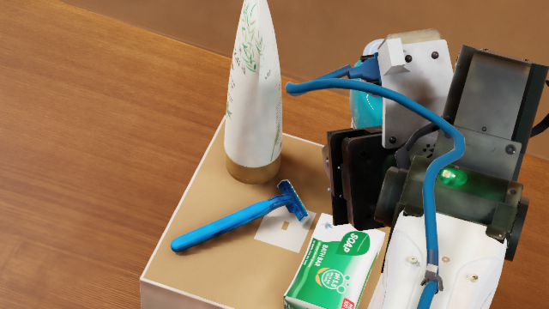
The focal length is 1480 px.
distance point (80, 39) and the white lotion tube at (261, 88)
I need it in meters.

approx. 0.39 m

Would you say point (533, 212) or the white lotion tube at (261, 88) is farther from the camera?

point (533, 212)

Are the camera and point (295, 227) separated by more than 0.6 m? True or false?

true

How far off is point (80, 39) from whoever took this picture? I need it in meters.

approx. 1.48 m

